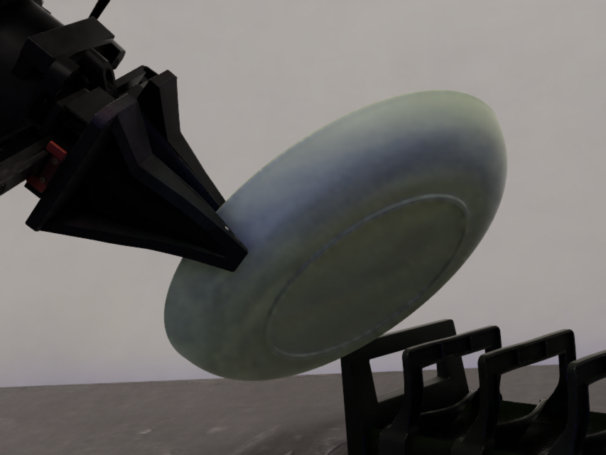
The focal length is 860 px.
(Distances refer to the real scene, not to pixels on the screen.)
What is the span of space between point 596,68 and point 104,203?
1.929 ft

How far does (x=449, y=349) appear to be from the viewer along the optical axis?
0.584 metres

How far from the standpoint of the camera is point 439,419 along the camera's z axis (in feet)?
1.934

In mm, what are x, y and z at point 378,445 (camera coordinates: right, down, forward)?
(50, 144, 570)

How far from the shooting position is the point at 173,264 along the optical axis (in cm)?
91.8

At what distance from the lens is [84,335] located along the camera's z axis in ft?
3.115

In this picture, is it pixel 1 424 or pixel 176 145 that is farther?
pixel 1 424

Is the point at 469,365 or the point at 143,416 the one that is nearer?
the point at 143,416

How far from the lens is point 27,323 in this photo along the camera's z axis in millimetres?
967

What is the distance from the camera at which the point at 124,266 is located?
932 millimetres

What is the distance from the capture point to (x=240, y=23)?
2.898 ft

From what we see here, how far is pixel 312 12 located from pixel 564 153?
281mm

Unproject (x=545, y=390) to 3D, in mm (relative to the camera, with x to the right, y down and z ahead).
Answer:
(202, 136, 726)

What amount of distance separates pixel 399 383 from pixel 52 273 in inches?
16.14

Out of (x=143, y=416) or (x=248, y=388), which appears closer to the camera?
(x=143, y=416)

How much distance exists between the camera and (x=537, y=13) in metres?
0.811

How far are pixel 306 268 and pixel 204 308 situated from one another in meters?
0.048
